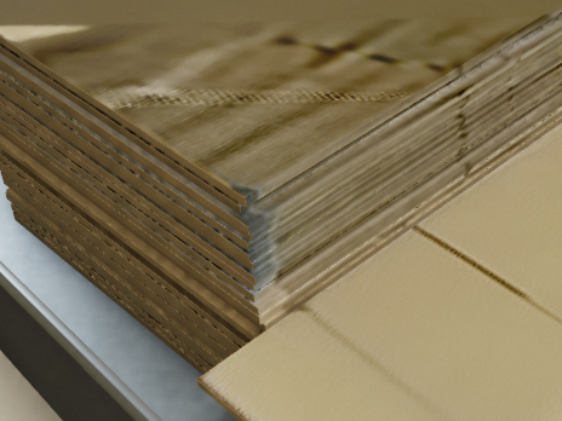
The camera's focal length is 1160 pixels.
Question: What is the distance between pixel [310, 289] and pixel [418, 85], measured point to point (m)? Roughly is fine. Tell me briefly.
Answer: Around 0.21m, point to point.

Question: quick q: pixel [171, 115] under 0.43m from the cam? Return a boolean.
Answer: false

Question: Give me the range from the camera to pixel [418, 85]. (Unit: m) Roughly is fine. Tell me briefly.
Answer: About 1.03m from the camera.

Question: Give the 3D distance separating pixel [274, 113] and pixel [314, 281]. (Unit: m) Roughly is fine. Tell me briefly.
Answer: Approximately 0.16m.

